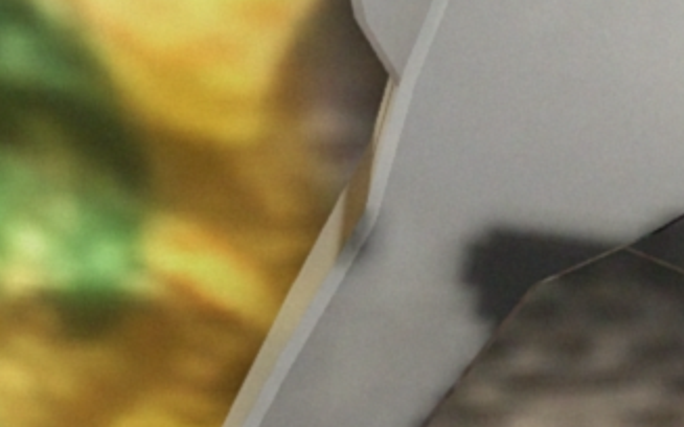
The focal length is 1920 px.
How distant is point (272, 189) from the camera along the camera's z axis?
0.112m

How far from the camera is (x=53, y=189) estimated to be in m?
0.115

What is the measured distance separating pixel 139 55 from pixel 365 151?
1.4 centimetres

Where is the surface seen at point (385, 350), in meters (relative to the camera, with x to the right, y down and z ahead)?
(0.002, 0.007, 0.101)

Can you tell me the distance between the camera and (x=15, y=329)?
122mm

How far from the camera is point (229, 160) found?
11.1 centimetres

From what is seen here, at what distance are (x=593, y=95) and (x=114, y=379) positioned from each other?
0.043 metres

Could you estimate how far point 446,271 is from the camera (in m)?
0.098

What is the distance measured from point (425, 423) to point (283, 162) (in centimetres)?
1.8

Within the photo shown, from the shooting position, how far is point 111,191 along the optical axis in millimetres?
114

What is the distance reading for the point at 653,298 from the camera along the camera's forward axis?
4.46 inches

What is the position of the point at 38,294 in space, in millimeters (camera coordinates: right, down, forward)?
(-19, 5, 120)

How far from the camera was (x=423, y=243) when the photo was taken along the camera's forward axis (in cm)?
9.7

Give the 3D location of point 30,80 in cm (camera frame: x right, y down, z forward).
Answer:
(-1.8, -0.8, 11.1)

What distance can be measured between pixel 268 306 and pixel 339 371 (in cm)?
1.5

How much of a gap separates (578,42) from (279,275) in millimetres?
30

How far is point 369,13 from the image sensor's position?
92mm
